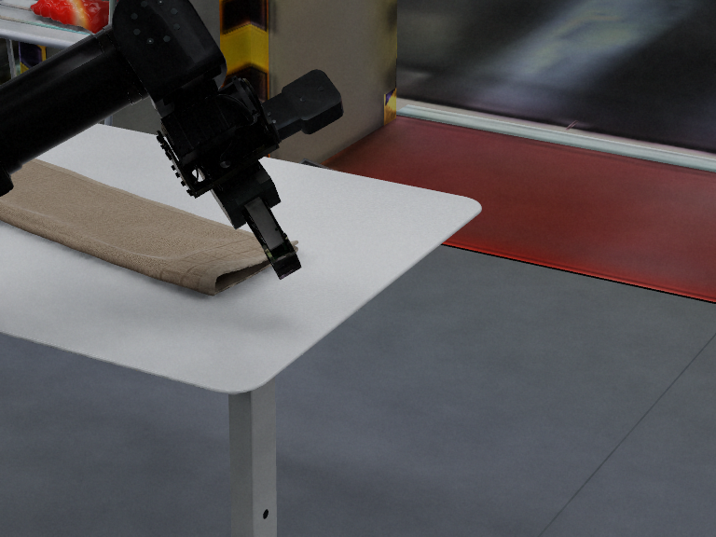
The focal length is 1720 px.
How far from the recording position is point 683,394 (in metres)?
3.410

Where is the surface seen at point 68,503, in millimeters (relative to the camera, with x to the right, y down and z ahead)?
(-505, 411, 3006)

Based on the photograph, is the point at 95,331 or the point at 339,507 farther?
the point at 339,507

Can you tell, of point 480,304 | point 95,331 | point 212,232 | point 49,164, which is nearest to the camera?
point 95,331

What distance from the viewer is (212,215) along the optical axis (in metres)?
2.133

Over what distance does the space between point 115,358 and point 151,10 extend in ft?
1.290

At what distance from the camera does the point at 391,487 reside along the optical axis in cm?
307.2

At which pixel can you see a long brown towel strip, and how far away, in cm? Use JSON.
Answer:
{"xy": [55, 192], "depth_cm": 217.6}

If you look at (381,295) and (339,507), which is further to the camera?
(381,295)

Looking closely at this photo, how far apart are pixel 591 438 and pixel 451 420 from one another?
26.8cm

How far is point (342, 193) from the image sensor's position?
2207 mm

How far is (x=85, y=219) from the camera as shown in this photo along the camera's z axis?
6.861ft

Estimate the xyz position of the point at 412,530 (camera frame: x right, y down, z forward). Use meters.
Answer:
(0.093, 0.448, 2.940)

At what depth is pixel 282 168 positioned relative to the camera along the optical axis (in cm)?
228.9

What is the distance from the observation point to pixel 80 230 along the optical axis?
6.741 feet

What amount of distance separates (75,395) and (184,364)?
166.2 centimetres

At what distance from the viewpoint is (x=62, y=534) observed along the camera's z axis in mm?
2916

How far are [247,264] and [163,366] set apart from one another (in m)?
0.228
